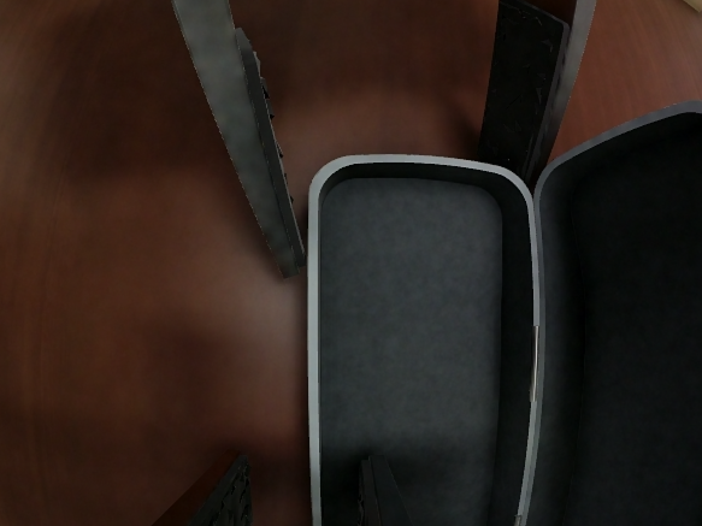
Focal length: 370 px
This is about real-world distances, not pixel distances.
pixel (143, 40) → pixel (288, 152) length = 7 cm
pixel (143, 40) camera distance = 10 cm
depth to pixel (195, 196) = 10 cm
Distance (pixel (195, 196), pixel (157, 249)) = 2 cm
